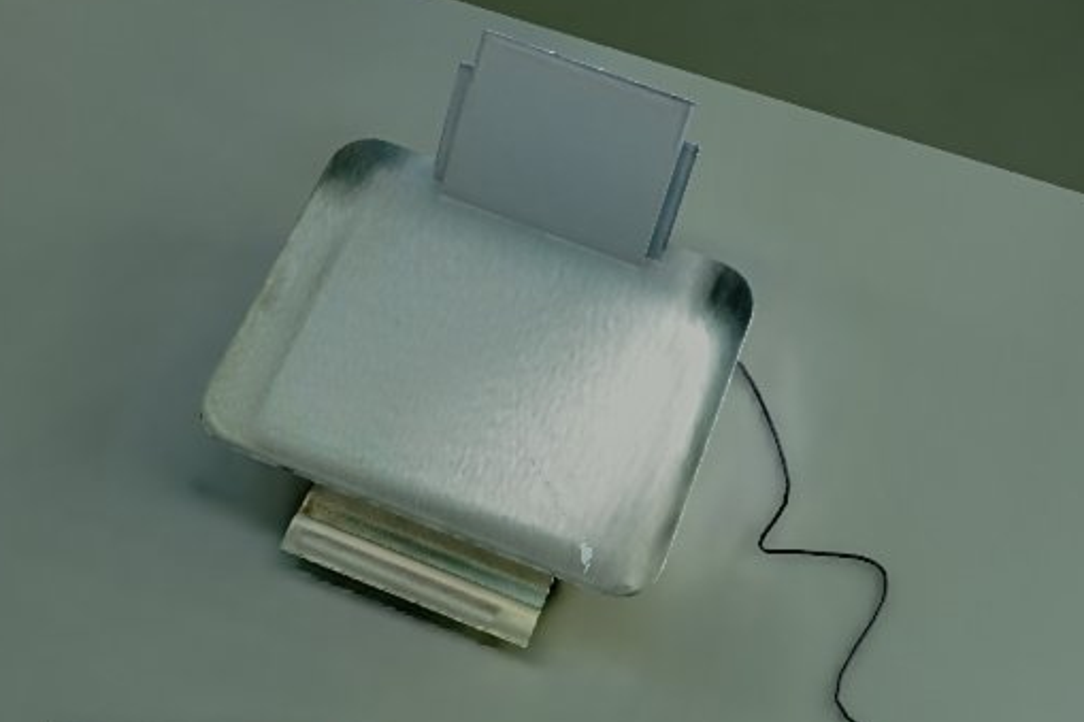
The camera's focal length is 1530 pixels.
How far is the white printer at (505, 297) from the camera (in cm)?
139.7
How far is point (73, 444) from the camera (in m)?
1.473
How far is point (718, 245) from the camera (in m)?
1.630
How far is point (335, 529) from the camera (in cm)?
142.1
